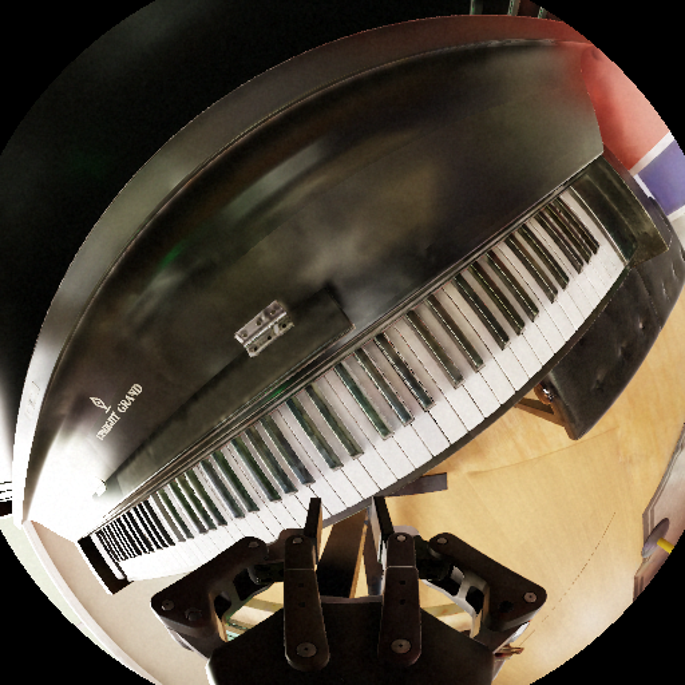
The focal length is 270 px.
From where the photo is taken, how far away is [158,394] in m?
0.19

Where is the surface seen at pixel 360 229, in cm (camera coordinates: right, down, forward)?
(1.3, -7.9, 17.6)

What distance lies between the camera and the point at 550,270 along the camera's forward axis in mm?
258

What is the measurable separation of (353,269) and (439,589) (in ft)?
0.66

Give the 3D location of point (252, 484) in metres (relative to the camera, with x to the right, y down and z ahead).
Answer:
(-0.118, 0.186, 0.303)

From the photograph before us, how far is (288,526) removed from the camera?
0.29 meters

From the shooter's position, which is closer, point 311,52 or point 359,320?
point 311,52

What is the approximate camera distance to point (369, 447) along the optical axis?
0.28 metres

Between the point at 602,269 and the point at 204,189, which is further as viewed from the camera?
the point at 602,269

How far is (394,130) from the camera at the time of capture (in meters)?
0.14

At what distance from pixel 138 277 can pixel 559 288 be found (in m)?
0.42

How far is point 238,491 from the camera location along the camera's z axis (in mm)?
293

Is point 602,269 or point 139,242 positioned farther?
point 602,269

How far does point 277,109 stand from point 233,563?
19.1cm

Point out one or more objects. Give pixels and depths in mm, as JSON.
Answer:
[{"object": "white key", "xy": [541, 351], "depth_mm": 253}, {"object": "black piano", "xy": [299, 166], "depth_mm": 140}]

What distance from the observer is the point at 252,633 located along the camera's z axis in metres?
0.04

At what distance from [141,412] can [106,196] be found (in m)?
0.19

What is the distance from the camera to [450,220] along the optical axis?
18.8 cm
